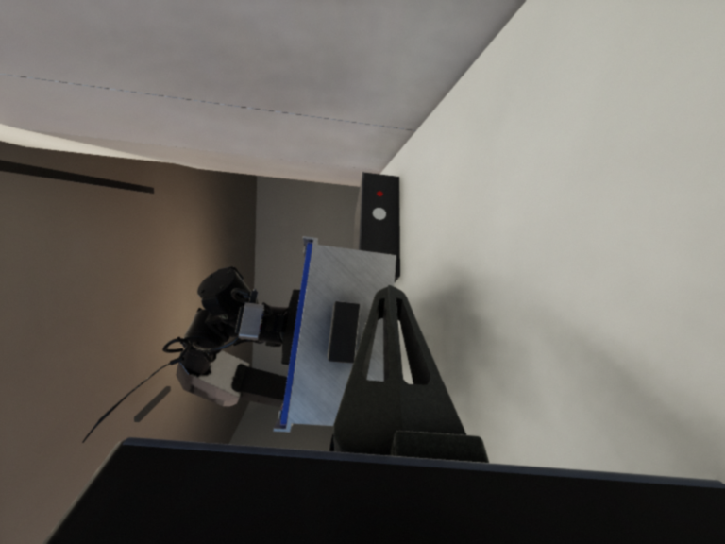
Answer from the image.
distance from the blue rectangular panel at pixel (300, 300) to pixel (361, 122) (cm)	38.5
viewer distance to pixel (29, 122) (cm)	68.0
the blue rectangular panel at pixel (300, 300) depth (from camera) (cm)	19.0
